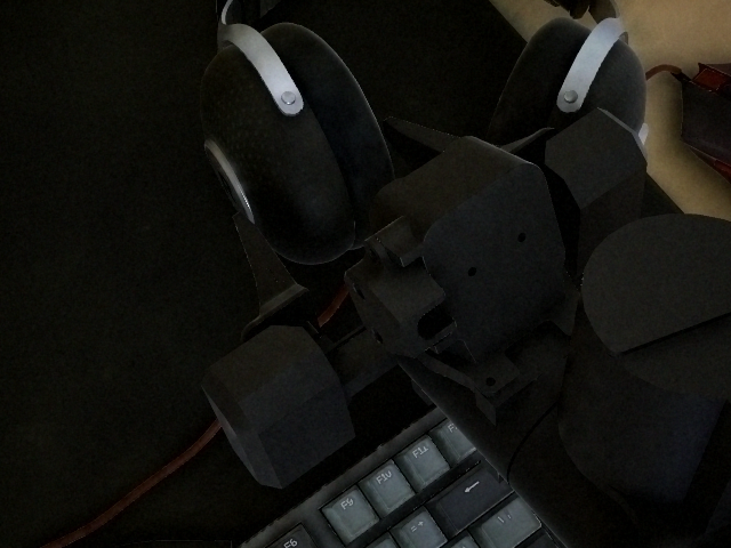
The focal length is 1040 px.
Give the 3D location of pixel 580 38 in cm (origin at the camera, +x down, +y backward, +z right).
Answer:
(-10.2, -45.3, 9.3)

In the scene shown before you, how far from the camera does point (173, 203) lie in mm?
503

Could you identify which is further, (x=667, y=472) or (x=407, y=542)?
(x=407, y=542)

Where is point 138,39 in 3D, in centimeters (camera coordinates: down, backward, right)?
(-11.9, -52.6, -11.5)

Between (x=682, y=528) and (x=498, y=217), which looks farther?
(x=498, y=217)

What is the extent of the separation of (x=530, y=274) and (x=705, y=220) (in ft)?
0.229

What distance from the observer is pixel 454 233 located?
31.2 centimetres

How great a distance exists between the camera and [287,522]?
1.440ft

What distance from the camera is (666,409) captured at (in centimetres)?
25.3

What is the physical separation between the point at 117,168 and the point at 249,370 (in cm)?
19.5

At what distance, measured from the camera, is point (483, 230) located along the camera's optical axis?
0.317m

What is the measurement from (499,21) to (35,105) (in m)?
0.242

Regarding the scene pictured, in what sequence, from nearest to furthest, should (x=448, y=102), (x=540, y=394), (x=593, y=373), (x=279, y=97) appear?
(x=593, y=373)
(x=540, y=394)
(x=279, y=97)
(x=448, y=102)

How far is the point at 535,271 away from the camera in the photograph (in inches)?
13.21

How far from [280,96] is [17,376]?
0.593 feet

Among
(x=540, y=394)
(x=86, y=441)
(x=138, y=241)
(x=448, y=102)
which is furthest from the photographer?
(x=448, y=102)

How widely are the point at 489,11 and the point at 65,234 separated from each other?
248 millimetres

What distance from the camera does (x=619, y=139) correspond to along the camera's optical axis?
0.387 m

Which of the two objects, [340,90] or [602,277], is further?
[340,90]

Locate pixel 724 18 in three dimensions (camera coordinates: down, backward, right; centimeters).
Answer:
(-13.9, -57.4, 19.6)

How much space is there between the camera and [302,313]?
37.2 centimetres

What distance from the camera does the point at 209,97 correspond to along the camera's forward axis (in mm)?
438

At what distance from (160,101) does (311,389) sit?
226 millimetres
